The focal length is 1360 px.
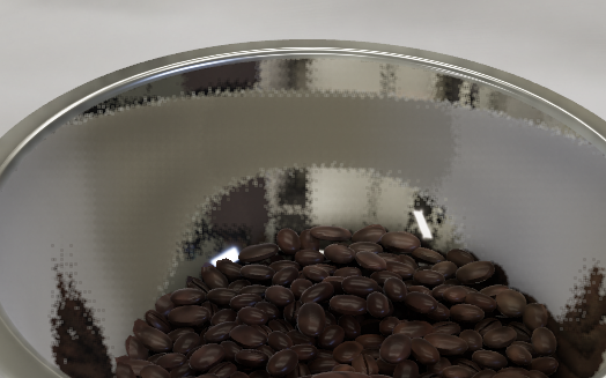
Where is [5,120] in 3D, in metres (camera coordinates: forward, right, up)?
(0.552, -0.119, 0.027)

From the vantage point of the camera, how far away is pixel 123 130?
0.427m

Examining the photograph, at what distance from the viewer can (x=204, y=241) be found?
1.473 ft

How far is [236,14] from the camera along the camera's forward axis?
2.082ft

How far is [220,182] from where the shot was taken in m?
0.450

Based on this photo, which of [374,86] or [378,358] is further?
[374,86]

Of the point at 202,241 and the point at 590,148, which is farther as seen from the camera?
the point at 202,241

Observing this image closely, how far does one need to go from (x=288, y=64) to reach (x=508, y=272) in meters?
0.098

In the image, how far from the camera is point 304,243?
0.454 m

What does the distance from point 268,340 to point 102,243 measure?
0.197 ft

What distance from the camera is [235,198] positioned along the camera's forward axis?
45.3 cm

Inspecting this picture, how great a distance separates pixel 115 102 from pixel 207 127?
0.035m

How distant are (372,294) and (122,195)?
0.085 metres

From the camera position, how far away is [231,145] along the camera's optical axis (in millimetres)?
449

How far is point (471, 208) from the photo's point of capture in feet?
1.453

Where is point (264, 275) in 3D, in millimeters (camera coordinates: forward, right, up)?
(441, -13, -28)
